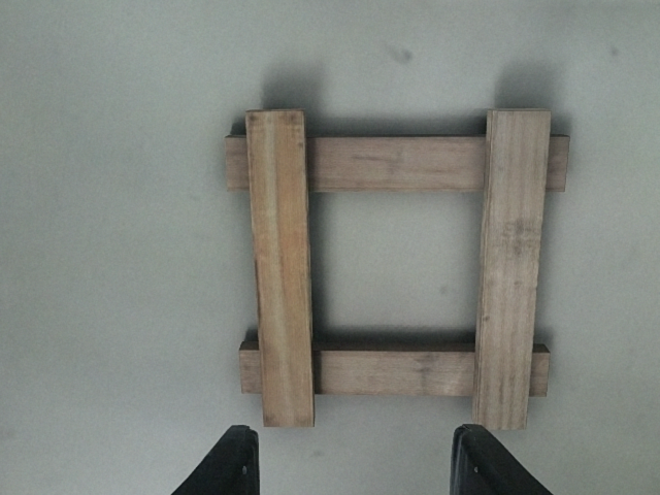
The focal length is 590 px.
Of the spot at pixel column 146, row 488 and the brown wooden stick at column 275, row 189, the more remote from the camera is the spot at pixel column 146, row 488.
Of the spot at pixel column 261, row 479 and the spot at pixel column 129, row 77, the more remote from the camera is the spot at pixel column 261, row 479.
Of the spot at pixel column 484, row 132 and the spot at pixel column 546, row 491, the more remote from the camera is the spot at pixel column 484, row 132.
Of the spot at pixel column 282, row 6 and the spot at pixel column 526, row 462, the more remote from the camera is the spot at pixel column 526, row 462.
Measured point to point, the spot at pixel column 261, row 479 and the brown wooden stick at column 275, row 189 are 0.120 metres apart.
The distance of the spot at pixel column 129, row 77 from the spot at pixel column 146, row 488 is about 0.157 metres.
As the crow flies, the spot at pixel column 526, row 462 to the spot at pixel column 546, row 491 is 0.148 metres.
